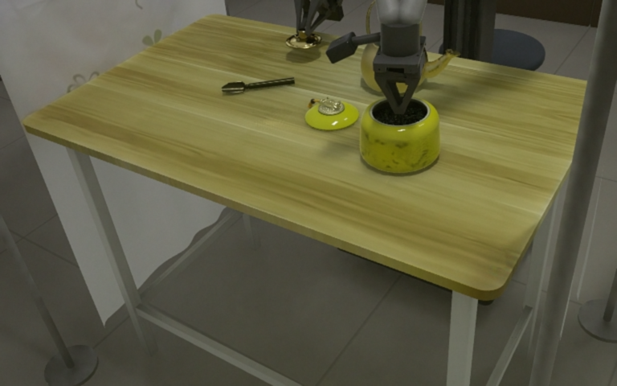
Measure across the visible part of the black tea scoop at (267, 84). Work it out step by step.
Physical span ~ 14.7 cm
Opposite edges: (221, 88), (294, 82)
Span in pixels = sqrt((294 - 221)**2 + (88 - 82)**2) = 73 px
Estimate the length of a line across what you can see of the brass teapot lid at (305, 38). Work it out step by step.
Physical span ~ 7.7 cm
Opposite edges: (287, 38), (322, 38)
Span in pixels = 322 - 287 = 35 px
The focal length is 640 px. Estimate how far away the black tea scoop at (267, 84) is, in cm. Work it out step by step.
Distance = focal length * physical span / span in pixels = 640 * 14.7 / 73 = 128.9 cm
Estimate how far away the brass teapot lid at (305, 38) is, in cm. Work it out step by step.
Distance = focal length * physical span / span in pixels = 640 * 7.7 / 35 = 140.8 cm
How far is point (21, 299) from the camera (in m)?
1.931
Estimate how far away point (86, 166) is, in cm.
134.4
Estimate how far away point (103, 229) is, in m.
1.436
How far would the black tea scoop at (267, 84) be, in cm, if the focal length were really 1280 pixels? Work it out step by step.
Distance = focal length * physical span / span in pixels = 1280 * 14.7 / 73 = 257.8 cm
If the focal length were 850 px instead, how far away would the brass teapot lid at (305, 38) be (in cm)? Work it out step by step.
Distance = focal length * physical span / span in pixels = 850 * 7.7 / 35 = 187.0 cm
